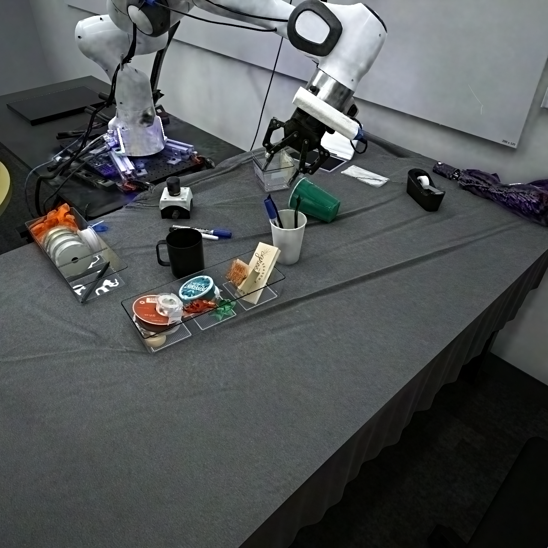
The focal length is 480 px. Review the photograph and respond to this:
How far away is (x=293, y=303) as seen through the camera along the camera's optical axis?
1.07 metres

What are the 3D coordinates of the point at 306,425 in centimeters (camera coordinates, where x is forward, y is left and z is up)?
(83.4, -5.7, -26.2)

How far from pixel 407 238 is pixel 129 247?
0.72 meters

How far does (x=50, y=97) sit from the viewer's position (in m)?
2.03

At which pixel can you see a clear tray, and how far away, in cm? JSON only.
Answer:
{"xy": [71, 271], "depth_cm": 111.9}

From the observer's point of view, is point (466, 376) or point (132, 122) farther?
point (466, 376)

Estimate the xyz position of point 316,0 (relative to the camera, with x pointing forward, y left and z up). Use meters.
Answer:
(0.884, -0.077, 0.502)

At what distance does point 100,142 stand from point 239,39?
83.6 centimetres

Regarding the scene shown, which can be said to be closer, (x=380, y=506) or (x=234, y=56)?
(x=380, y=506)

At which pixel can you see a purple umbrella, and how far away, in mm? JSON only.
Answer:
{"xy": [522, 206], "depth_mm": 1328}

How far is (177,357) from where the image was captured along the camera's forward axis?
949 millimetres

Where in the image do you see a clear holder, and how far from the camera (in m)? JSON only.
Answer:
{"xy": [271, 179], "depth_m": 1.426}

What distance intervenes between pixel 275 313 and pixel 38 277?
570mm

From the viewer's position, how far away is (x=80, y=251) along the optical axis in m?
1.12

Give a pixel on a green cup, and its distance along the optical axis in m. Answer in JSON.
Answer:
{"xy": [310, 193], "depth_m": 1.309}

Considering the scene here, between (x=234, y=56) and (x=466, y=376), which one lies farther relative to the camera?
(x=234, y=56)

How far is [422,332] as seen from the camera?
1.01 m

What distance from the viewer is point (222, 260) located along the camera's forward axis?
1.20m

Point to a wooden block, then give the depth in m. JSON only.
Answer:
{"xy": [241, 272], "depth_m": 1.021}

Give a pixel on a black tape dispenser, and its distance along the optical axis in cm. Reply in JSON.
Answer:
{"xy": [429, 197], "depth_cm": 134.9}

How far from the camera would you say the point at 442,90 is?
58.08 inches

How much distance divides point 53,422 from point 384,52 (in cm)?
142.1

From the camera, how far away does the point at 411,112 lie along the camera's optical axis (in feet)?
5.19
